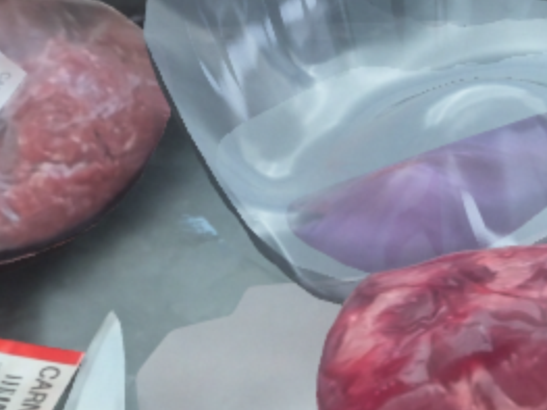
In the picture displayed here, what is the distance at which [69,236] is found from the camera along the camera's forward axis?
0.844 metres

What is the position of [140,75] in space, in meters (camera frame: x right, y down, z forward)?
(-0.065, -0.063, 0.883)

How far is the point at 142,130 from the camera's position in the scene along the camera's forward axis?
2.866 ft

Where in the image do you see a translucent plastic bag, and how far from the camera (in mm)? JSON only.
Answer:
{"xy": [419, 157], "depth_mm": 768}

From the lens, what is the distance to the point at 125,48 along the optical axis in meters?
0.888

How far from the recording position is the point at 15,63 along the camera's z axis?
2.824 ft

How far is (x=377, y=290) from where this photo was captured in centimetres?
75.0

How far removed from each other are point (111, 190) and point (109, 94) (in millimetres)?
47

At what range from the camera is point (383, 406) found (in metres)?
0.680

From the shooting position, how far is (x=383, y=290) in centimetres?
74.7

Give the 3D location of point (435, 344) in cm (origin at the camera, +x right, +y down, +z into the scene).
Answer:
(6.1, 5.2, 69.0)

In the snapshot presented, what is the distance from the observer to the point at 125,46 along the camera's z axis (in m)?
0.889
